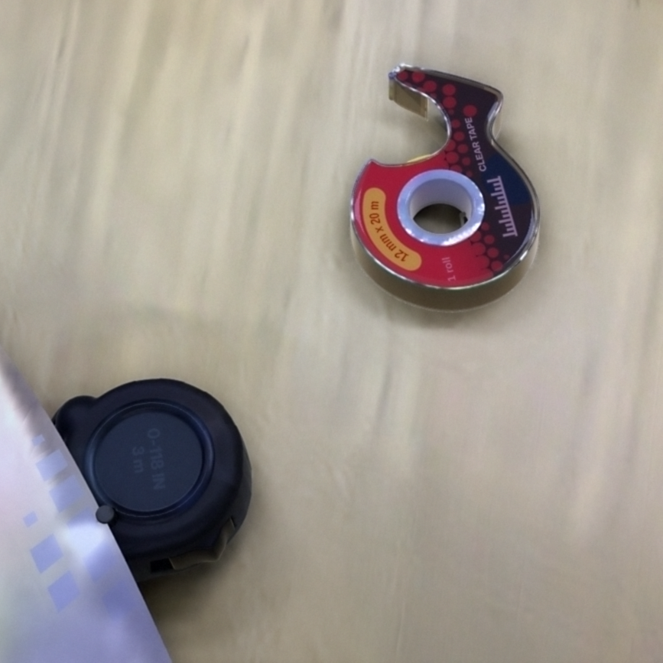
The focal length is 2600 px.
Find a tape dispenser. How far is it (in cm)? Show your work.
Position in the image: (496, 264)
Edges: (362, 168), (539, 223)
Span in pixels = sqrt((539 - 362)^2 + (223 - 168)^2) = 185 px
Real span: about 6.3 cm
Distance from the camera = focal length * real span / span in pixels = 2600 * 6.3 / 185 = 88.5 cm
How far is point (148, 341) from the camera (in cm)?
88.1
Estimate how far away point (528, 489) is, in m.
0.849
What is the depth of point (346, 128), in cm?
91.7
